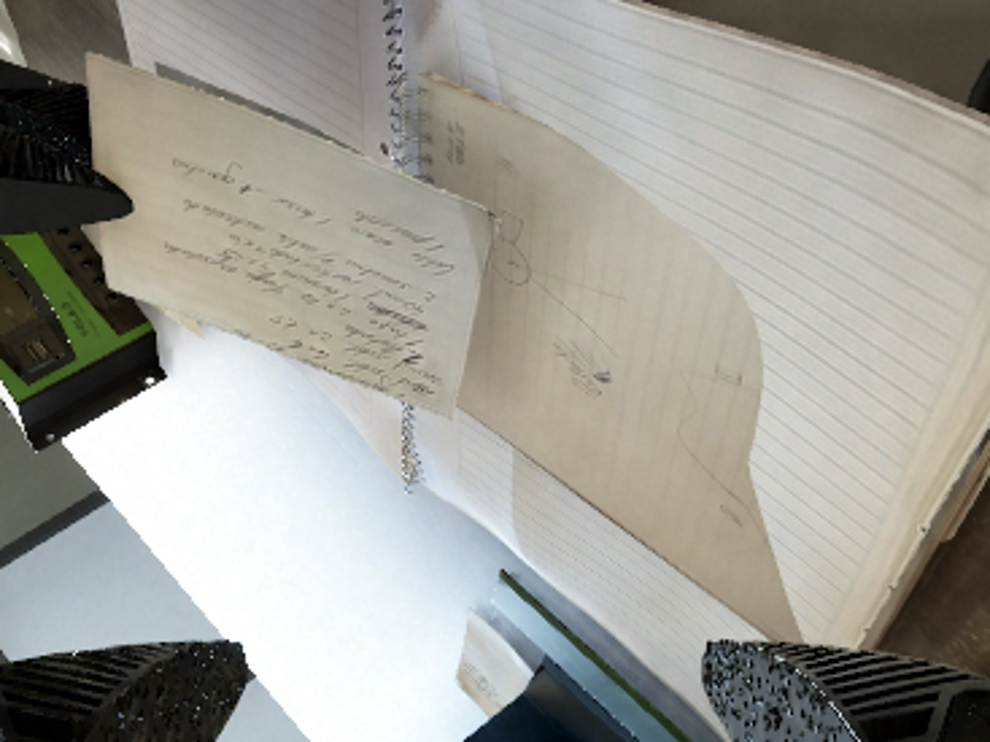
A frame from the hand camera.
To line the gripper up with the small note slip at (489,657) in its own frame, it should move 0.01 meters right and 0.19 meters down.
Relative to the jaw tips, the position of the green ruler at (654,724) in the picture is lower.
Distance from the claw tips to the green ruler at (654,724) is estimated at 0.32 meters.
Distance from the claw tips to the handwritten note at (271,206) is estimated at 0.19 meters.
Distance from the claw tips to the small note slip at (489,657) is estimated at 0.40 meters.
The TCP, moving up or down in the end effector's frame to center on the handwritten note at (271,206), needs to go 0.07 meters up.
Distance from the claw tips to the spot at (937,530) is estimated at 0.15 meters.
